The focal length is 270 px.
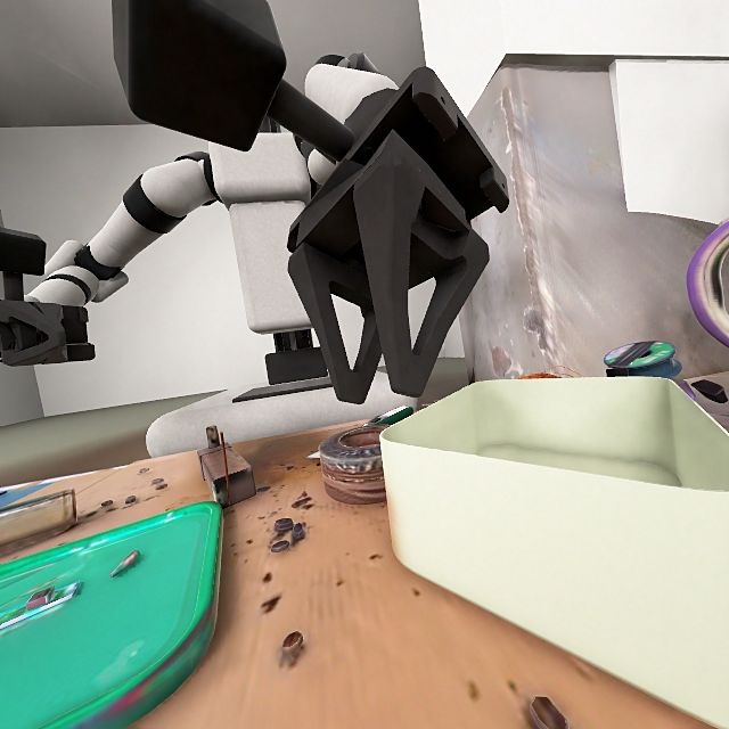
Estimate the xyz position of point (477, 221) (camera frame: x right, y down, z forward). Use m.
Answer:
(0.208, -0.263, 0.498)

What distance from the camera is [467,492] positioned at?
11.1cm

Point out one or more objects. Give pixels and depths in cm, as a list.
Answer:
- purplish-brown flake (547,713): 7.9 cm
- flat printed sheet (19,491): 34.3 cm
- small narrow electronic strip (56,596): 14.6 cm
- pale green open box (598,464): 21.1 cm
- shiny metal pipe (14,523): 20.8 cm

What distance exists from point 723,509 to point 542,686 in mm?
79

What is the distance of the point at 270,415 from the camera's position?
45.5 cm

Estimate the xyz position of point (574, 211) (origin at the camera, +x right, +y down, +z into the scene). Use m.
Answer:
(0.320, -0.233, 0.412)

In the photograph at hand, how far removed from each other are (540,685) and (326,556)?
106 mm

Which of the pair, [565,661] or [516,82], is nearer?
[565,661]

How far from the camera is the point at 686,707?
7.6 centimetres

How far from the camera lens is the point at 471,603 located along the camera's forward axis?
11.9 centimetres

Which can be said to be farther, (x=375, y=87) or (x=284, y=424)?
(x=284, y=424)

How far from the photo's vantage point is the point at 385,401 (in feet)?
1.59

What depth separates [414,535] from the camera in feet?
0.43

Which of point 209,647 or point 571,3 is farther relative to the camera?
point 571,3

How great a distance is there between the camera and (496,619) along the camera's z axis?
0.365ft

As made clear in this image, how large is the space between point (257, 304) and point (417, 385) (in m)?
0.57

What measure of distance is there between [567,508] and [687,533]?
1.01 inches

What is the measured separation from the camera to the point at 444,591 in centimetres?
12.6
